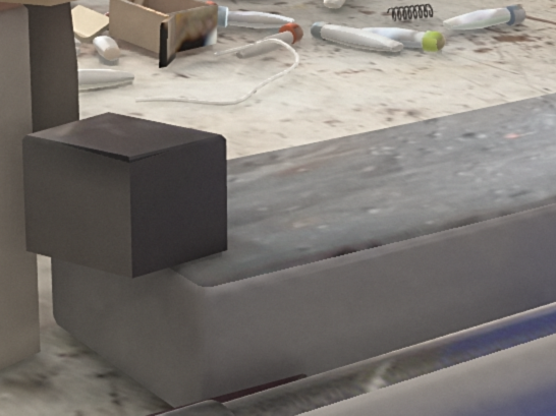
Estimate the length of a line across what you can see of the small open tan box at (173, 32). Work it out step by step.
Physical size ~ 3.1 cm
Edges: (109, 15), (215, 43)
Apparent size = sqrt((215 - 109)**2 + (43 - 15)**2) = 110 px
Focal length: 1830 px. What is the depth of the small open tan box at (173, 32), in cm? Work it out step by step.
Distance = focal length * physical size / apparent size = 1830 * 3.1 / 110 = 51.6 cm
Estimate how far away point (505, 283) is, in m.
0.315
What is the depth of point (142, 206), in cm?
27.5
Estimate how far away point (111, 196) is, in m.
0.275
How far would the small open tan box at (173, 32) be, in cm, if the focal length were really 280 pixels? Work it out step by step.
Distance = focal length * physical size / apparent size = 280 * 3.1 / 110 = 7.9 cm
